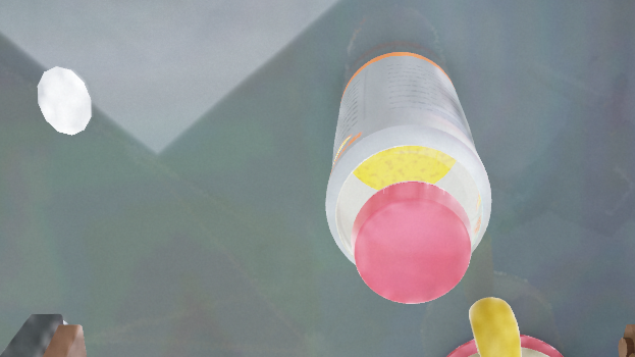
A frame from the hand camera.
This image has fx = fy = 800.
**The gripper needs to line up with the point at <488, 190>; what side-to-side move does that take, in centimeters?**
right by 5.8 centimeters

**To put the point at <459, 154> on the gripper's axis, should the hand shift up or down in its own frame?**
down

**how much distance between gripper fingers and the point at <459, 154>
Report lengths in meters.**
approx. 0.158 meters

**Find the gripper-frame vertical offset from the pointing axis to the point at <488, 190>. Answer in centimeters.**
down by 3.6 centimeters

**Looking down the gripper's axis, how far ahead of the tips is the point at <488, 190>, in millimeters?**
approx. 152 millimeters

